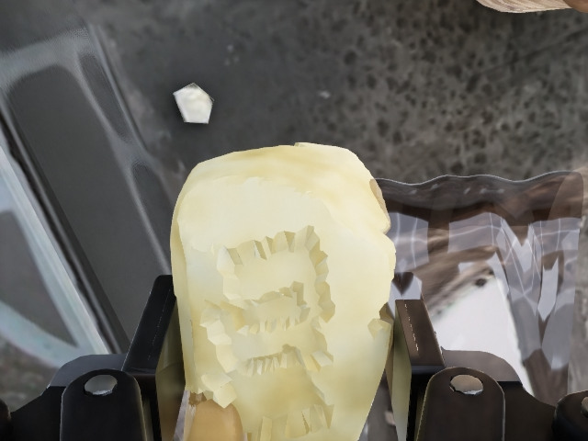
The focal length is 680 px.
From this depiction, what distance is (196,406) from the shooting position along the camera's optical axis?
14.2 cm

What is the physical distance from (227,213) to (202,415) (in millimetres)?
45

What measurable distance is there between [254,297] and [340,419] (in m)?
0.032

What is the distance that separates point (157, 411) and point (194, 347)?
0.019 metres

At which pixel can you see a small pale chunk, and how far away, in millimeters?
(190, 96), 382 millimeters

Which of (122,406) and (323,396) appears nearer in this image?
(122,406)

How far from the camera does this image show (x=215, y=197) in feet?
0.414

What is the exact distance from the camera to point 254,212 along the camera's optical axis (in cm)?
12.4

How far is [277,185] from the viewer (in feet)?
0.413

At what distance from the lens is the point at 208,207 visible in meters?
0.126

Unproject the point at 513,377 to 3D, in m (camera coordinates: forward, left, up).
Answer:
(0.114, -0.037, -0.026)

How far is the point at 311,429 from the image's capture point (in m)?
0.138

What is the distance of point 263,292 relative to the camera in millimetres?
129

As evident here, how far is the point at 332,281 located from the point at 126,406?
4.3cm

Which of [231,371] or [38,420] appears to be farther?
[231,371]

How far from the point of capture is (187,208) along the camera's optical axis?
0.126 meters

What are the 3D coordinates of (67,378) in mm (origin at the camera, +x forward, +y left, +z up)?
(116, 39, -27)

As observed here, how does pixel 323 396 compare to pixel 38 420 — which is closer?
pixel 38 420
